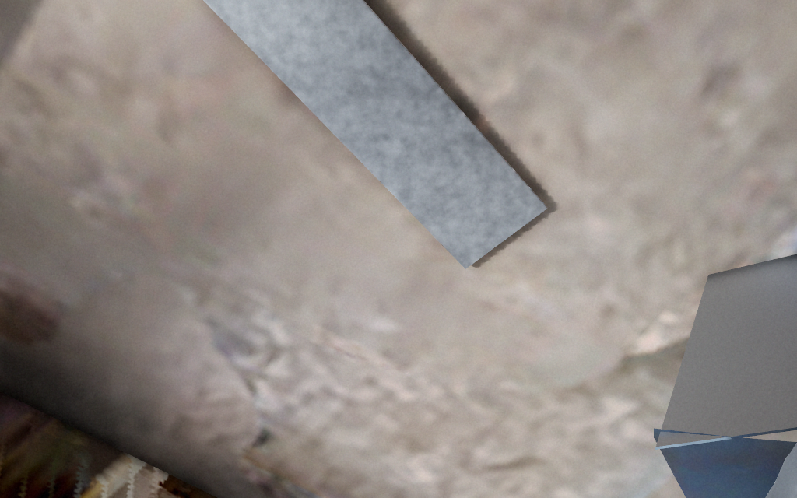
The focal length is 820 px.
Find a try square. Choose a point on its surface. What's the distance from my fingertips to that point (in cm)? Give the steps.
Where the fingertips would meet: pixel (367, 394), depth ≈ 9.7 cm
Try square: pixel (381, 93), depth ≈ 18.0 cm
Forward = object depth − fingertip depth = 18.0 − 9.7 = 8.3 cm
Right of the fingertips ≈ 0.0 cm
Down from the fingertips ≈ -5.1 cm
Distance = √(forward² + right² + down²) = √(8.3² + 0.0² + (-5.1)²) = 9.7 cm
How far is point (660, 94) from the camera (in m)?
0.18
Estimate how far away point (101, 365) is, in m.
0.22
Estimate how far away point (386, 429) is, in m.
0.23
